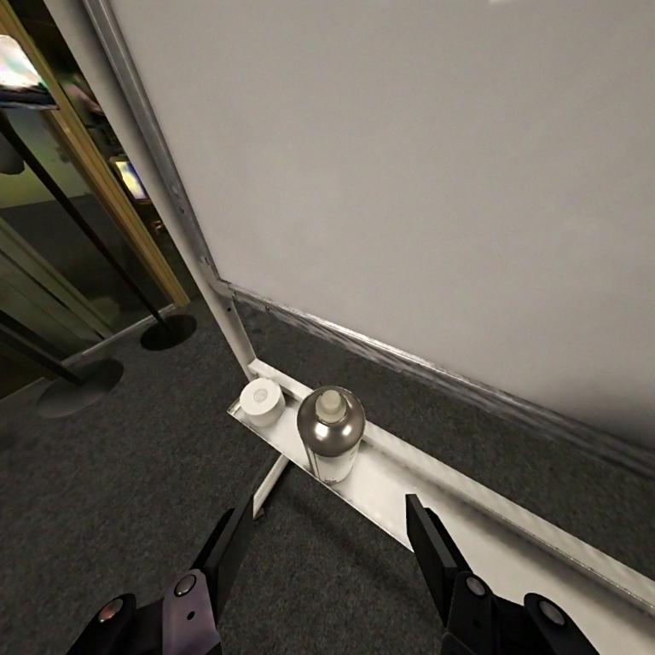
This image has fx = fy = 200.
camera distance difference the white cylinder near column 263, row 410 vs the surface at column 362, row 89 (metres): 0.217
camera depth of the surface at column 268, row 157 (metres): 0.111
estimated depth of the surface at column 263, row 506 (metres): 0.746
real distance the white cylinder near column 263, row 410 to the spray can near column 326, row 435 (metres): 0.160
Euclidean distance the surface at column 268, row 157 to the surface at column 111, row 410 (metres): 1.485
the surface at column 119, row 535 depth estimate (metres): 0.696
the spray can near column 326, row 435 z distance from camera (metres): 0.168
